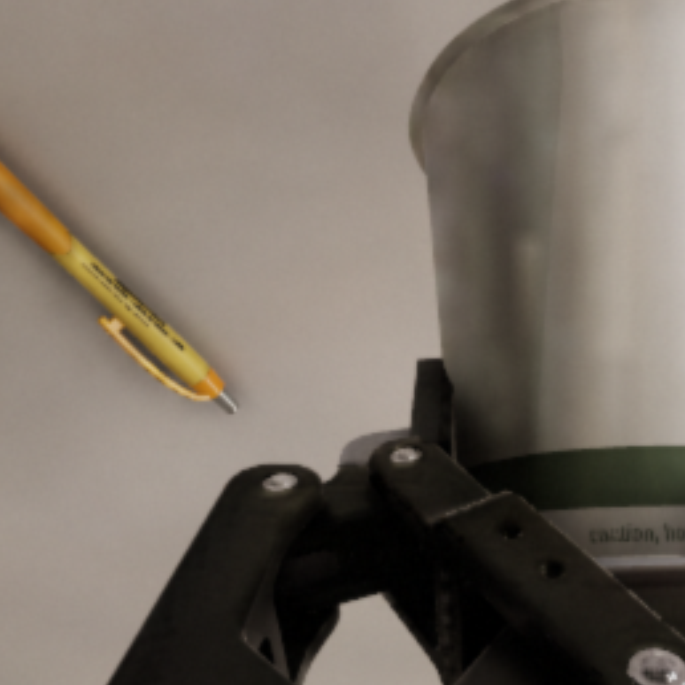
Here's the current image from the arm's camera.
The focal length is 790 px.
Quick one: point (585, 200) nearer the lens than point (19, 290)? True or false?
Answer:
true
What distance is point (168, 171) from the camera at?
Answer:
roughly 0.260 metres
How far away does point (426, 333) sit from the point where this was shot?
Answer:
roughly 0.287 metres
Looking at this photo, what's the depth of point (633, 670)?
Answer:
roughly 0.069 metres
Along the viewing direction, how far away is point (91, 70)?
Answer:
roughly 0.245 metres
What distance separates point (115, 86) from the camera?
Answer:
roughly 0.247 metres
